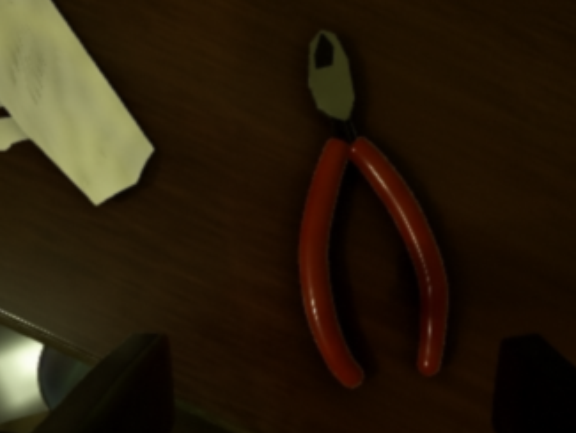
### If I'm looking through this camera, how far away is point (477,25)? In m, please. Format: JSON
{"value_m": 0.173}

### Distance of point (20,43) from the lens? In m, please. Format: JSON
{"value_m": 0.181}

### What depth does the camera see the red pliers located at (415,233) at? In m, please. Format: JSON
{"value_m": 0.157}

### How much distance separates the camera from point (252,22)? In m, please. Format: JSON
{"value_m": 0.180}

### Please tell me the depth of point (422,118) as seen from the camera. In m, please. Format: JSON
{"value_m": 0.171}

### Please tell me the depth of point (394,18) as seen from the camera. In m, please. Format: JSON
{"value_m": 0.176}

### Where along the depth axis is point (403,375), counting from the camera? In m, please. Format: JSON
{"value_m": 0.162}

